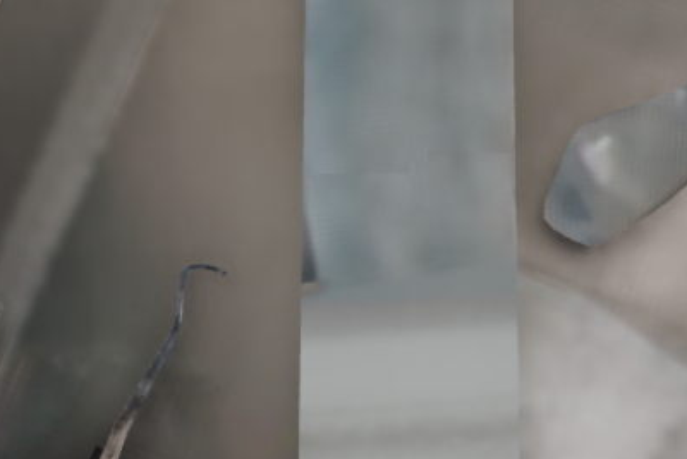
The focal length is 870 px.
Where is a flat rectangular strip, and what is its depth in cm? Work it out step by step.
Location: (375, 88)
Edges: (302, 230), (516, 230)
Apparent span = 516 - 302 = 214 px
Actual span ≈ 5.0 cm
Depth = focal length * actual span / apparent span = 870 * 5.0 / 214 = 20.3 cm
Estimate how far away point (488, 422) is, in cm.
19.6
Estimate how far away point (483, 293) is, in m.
0.200
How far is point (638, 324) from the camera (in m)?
0.200
